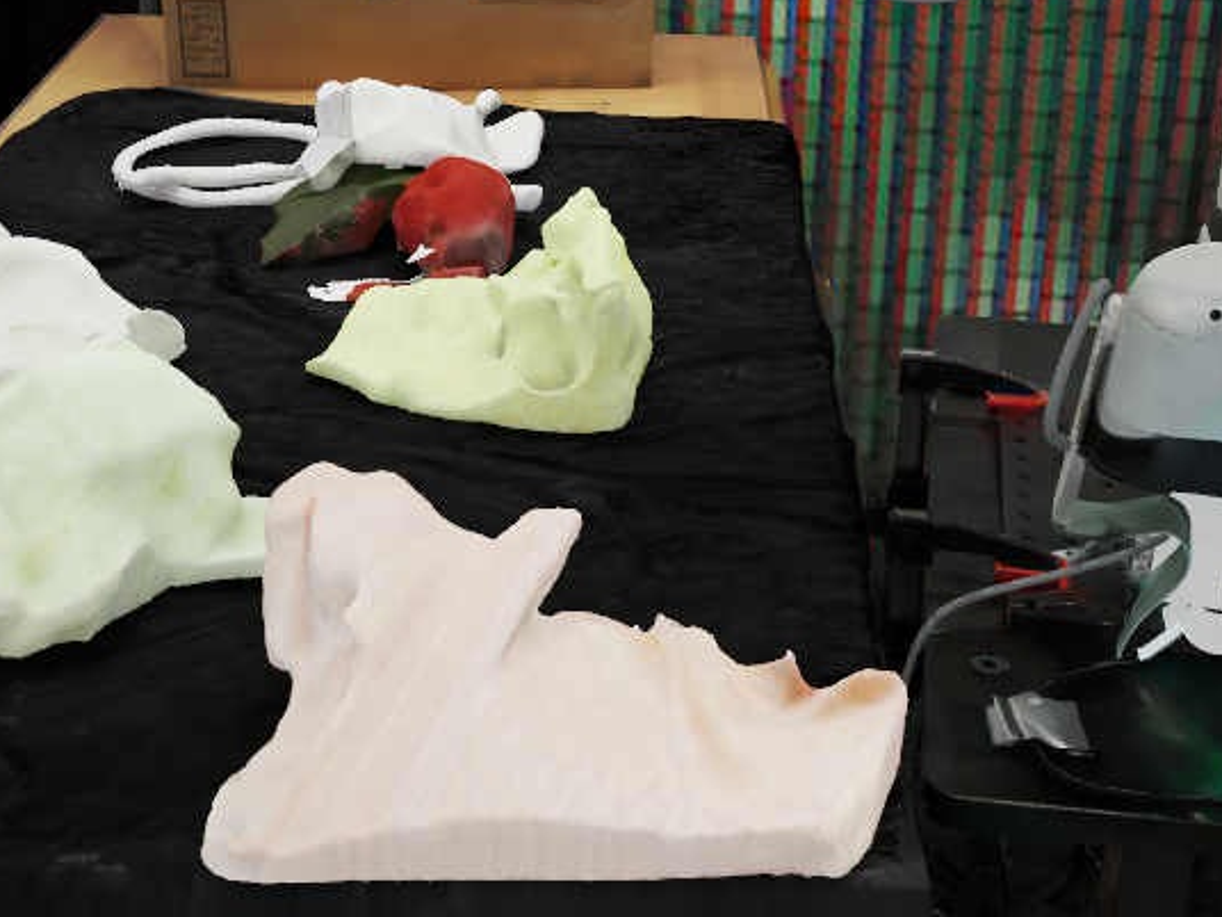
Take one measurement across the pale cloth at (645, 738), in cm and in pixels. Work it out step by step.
Physical size: about 25.1 cm
Edges: (280, 670), (891, 785)
Size in the image = sqrt((891 - 280)^2 + (785 - 670)^2) = 622 px
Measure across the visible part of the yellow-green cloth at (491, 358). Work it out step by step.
Physical size: about 15.4 cm
Edges: (394, 405), (644, 287)
Size in the image = sqrt((644 - 394)^2 + (405 - 287)^2) = 276 px
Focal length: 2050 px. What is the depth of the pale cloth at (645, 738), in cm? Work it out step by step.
Distance from the camera = focal length * physical size / size in the image = 2050 * 25.1 / 622 = 82.7 cm
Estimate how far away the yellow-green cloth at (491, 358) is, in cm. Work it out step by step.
Distance from the camera = focal length * physical size / size in the image = 2050 * 15.4 / 276 = 114.4 cm
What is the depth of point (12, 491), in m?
0.927
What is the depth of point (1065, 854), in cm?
221.6
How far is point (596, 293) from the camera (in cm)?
109.8
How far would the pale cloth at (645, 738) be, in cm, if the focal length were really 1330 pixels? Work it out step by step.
Distance from the camera = focal length * physical size / size in the image = 1330 * 25.1 / 622 = 53.7 cm
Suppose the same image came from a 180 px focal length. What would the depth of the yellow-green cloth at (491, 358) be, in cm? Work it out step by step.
Distance from the camera = focal length * physical size / size in the image = 180 * 15.4 / 276 = 10.0 cm
